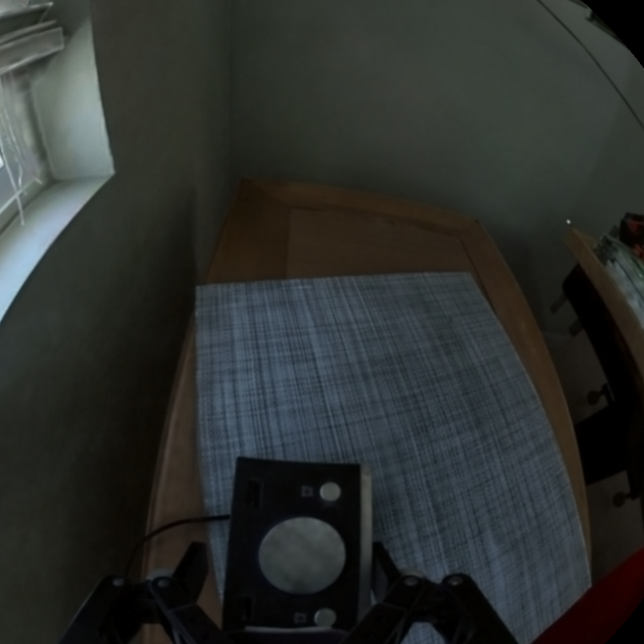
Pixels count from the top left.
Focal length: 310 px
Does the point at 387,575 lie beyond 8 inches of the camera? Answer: No.
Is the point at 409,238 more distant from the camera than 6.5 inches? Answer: Yes.
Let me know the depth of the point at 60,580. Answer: 4.3 inches.
